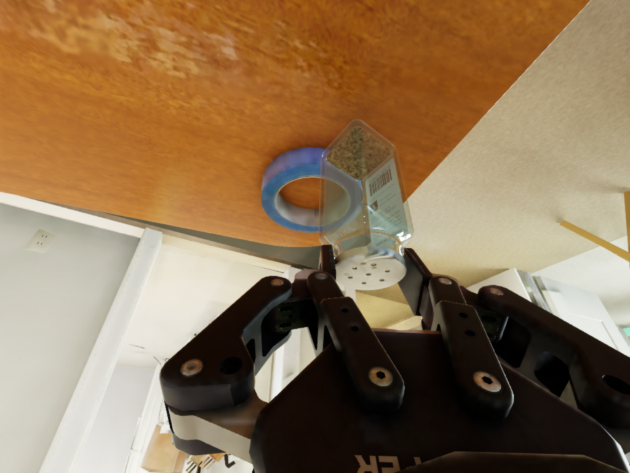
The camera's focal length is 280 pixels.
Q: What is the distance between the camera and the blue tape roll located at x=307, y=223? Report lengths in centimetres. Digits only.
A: 33.4
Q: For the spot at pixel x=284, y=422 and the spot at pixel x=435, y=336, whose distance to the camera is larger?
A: spot at pixel x=435, y=336
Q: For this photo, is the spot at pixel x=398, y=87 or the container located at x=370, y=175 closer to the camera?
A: container located at x=370, y=175
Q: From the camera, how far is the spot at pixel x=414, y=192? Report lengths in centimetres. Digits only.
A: 141.1
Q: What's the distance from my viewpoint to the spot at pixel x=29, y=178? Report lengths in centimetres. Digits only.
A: 30.7
